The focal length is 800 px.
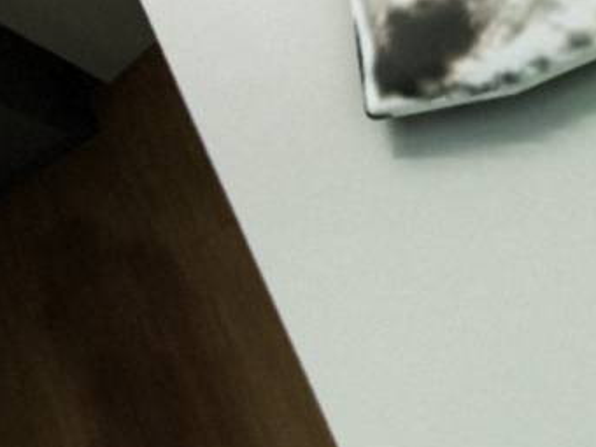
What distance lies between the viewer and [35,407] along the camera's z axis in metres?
1.244

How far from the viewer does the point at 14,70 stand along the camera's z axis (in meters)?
1.151

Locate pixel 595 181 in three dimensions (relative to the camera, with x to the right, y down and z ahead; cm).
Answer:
(8.1, -1.2, 21.2)

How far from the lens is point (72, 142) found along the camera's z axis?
4.247ft

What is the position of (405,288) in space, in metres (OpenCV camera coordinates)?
(0.032, 0.019, 0.231)

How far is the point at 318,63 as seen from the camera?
0.857 ft

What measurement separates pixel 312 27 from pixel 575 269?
0.386ft

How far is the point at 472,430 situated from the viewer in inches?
8.38

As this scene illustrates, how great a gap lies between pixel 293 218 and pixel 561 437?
10.4cm

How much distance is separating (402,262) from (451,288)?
0.056 feet

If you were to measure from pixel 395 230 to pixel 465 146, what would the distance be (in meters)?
0.032

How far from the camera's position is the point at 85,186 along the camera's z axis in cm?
129.4

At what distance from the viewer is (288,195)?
0.256m

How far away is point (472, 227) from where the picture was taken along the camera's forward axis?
0.225m

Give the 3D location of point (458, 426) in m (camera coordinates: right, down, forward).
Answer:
(0.044, 0.056, 0.215)

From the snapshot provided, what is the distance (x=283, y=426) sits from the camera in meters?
1.048

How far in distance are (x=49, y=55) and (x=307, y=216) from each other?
1128 mm

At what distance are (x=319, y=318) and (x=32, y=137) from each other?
1.006 metres
